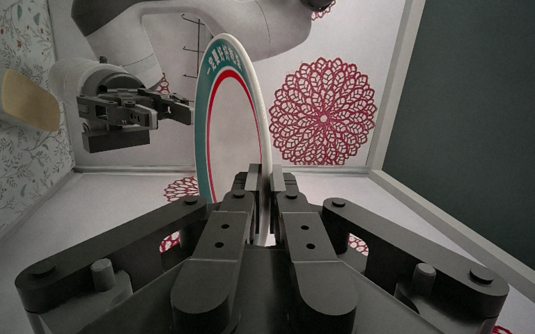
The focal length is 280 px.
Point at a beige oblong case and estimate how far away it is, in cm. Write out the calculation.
Pixel: (33, 100)
Edges: (30, 79), (30, 130)
Span in the image = 130 - 79 = 51 px
Physical span ≈ 9.7 cm
Distance = focal length · physical span / span in the image = 280 · 9.7 / 51 = 53.3 cm
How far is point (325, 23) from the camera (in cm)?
82.7
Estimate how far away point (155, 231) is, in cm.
9.0
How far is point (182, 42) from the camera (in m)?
0.772
